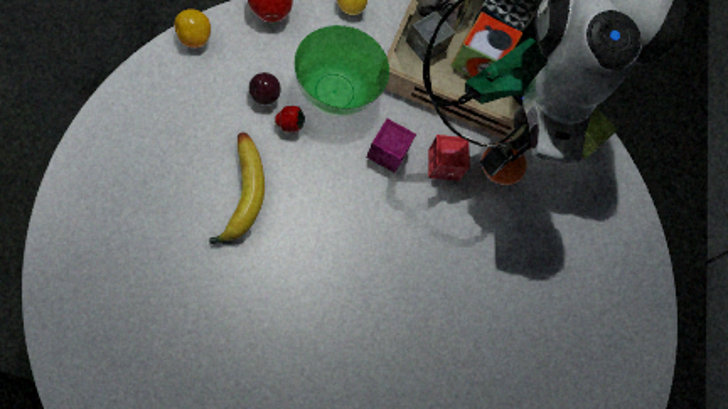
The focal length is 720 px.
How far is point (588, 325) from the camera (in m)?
1.117
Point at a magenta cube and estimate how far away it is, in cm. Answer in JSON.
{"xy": [385, 152], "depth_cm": 113.0}
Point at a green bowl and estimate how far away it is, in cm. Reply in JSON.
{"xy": [344, 59], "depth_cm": 121.3}
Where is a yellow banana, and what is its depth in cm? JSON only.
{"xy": [251, 157], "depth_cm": 109.5}
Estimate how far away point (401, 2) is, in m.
1.308
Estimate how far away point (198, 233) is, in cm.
107.1
